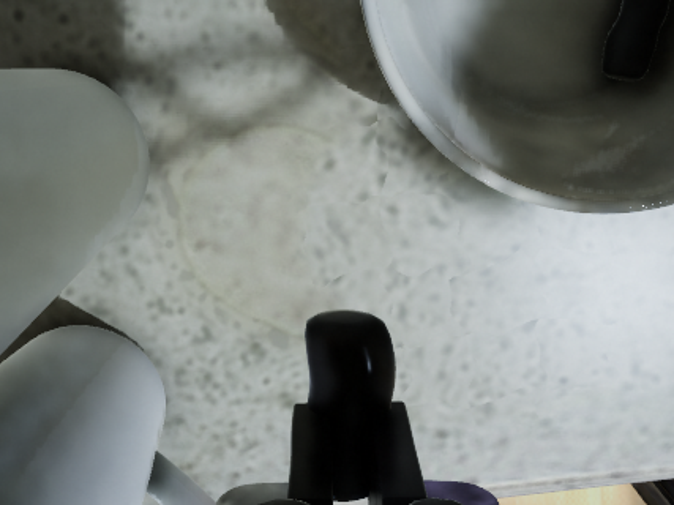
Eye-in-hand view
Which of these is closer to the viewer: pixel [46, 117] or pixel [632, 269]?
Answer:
pixel [46, 117]
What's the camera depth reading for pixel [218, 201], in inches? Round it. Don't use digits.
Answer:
thirteen inches
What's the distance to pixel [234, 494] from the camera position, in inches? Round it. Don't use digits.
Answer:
five inches
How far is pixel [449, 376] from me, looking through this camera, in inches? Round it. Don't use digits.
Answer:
thirteen inches
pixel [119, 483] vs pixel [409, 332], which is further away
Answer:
pixel [409, 332]
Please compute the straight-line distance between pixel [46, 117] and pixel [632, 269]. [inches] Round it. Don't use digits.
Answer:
ten inches
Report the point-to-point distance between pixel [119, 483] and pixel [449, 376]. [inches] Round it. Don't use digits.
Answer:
six inches
